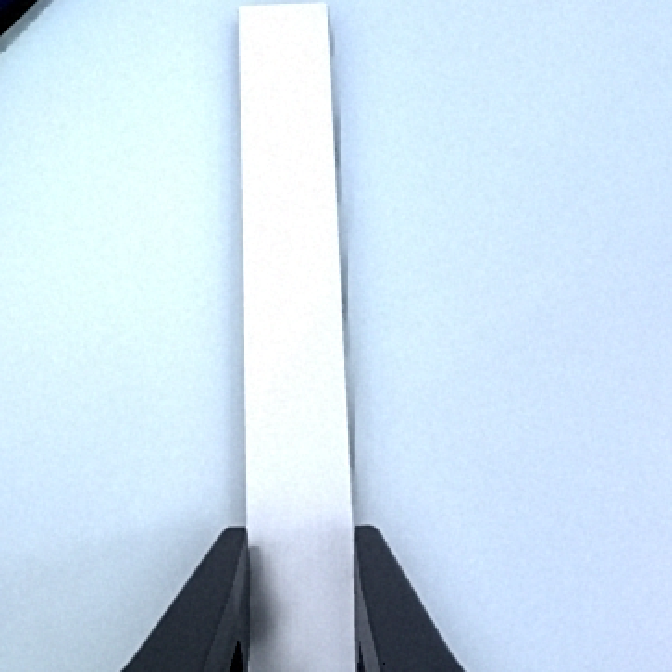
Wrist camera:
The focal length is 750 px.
What's the depth of the white strip at (x=308, y=639) in this frame? In millimeters, please.
Answer: approximately 108mm
What depth would a depth sensor at the camera report for point (x=280, y=495)? In millimeters, please.
Answer: approximately 112mm
Compare point (x=221, y=563) with point (x=289, y=113): which one is closer to the camera?
Answer: point (x=221, y=563)
Not the pixel distance, the real one: how far is the white strip at (x=308, y=639) from point (x=287, y=97)? In millimeters, please.
Answer: approximately 87mm
Tell which is farther away: point (x=206, y=611) or point (x=274, y=269).
Answer: point (x=274, y=269)
Estimate the camera's range to point (x=287, y=97). In millimeters, please.
Answer: approximately 128mm
How far does point (x=332, y=469) lie from the point of view of this shot? In millimeters, please.
Answer: approximately 113mm
